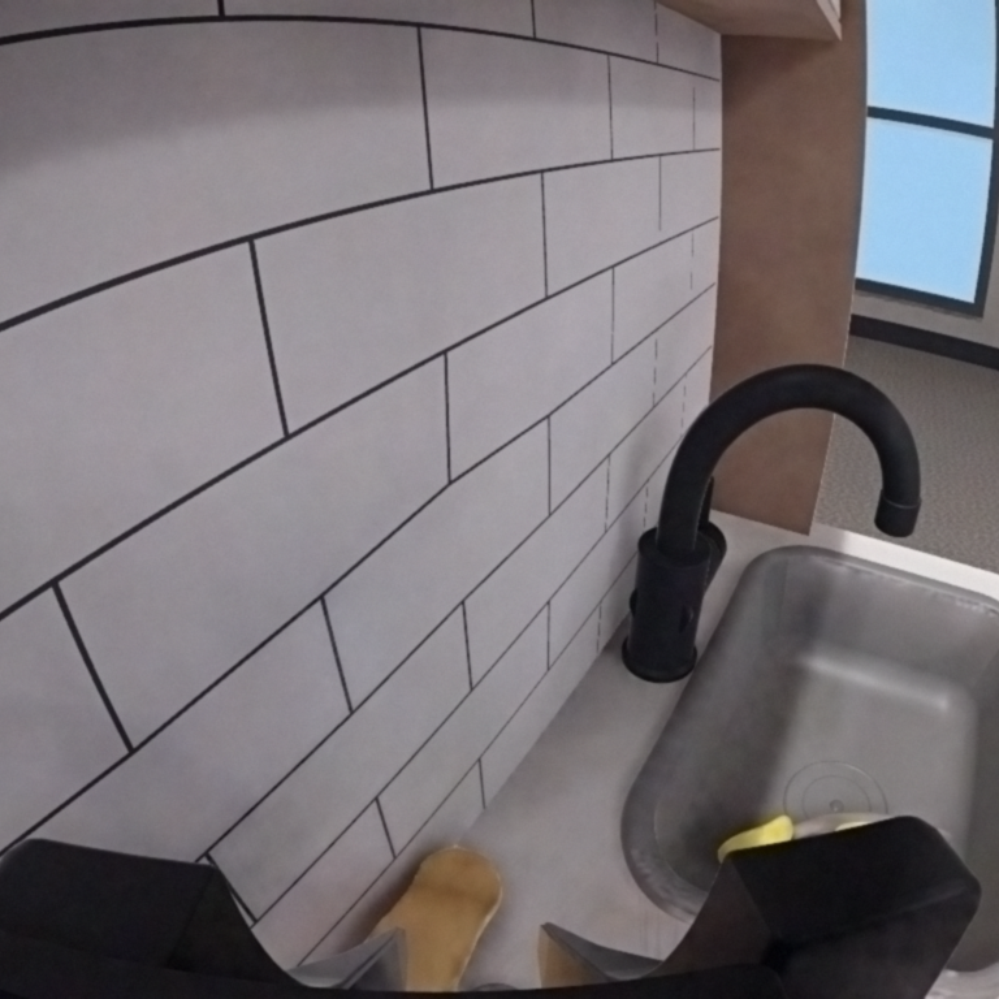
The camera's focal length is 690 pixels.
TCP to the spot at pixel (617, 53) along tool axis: 11.6 centimeters
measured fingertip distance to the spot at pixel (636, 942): 9.8 centimeters
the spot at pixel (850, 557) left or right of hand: Right
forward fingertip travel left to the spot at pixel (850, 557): 22.7 centimeters
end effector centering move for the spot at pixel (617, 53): Right by 4.9 centimeters, up by 22.5 centimeters
